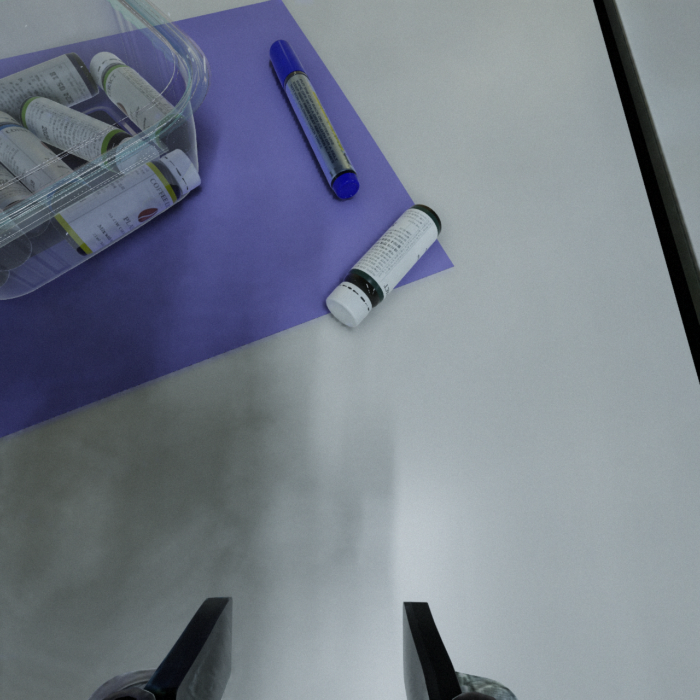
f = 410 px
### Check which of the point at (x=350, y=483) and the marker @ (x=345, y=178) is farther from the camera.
the marker @ (x=345, y=178)

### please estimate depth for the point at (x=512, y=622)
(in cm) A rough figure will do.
18 cm

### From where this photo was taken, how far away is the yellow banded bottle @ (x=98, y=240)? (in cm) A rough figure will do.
21 cm

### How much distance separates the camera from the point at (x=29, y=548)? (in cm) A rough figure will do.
18 cm

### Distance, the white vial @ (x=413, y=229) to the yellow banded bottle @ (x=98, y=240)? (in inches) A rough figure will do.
7 in

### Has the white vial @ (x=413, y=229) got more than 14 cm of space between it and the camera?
yep

